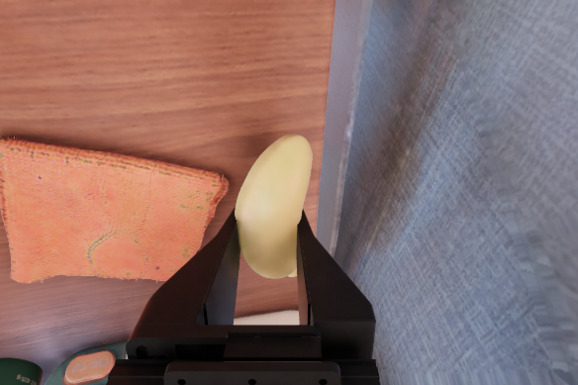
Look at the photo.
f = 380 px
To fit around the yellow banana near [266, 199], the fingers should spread 3.1 centimetres.
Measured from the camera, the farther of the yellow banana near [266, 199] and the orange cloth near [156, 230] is the orange cloth.
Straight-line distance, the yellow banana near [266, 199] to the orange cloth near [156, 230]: 10.1 centimetres.
